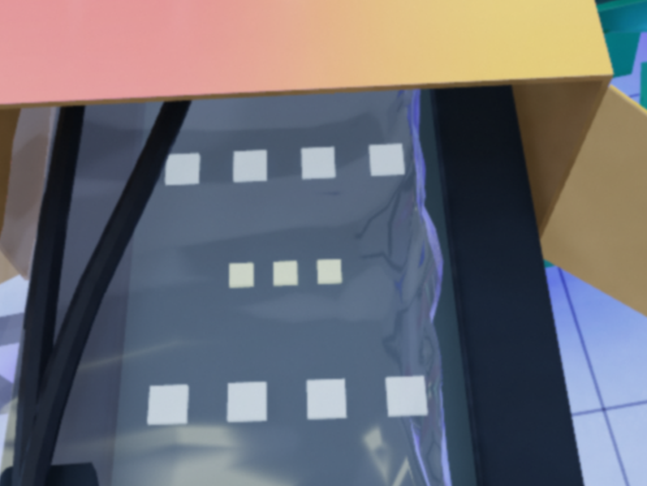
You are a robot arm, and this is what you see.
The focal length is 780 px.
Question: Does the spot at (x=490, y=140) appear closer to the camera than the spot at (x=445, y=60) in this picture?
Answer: no

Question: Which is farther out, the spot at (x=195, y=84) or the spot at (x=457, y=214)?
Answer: the spot at (x=457, y=214)

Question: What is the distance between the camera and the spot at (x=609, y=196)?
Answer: about 9 centimetres

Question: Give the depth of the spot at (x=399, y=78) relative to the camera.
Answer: about 8 centimetres

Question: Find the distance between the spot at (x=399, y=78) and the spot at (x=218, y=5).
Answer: about 2 centimetres

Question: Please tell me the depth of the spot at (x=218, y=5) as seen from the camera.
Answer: about 9 centimetres

